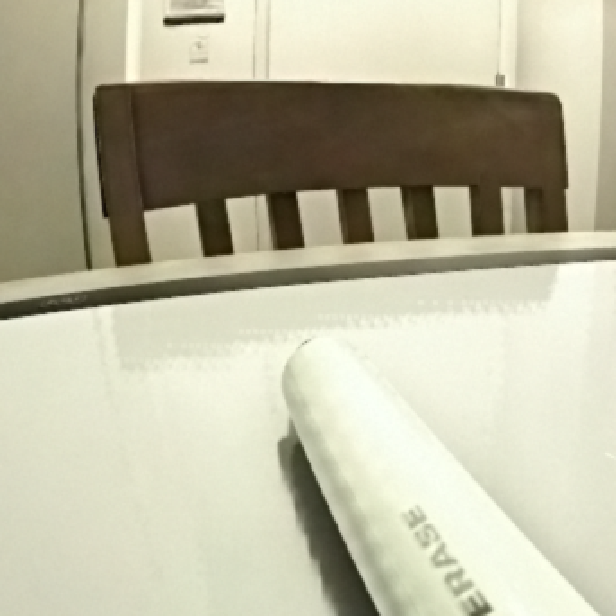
depth to the chair seen at 415,146	489 millimetres
the surface at 329,428 depth value	83 millimetres
depth margin the surface at 142,243 over the surface at 509,338	246 millimetres
depth diff the surface at 291,117 - the surface at 191,360	299 millimetres
deeper of the surface at 597,44 and the surface at 151,167	the surface at 597,44
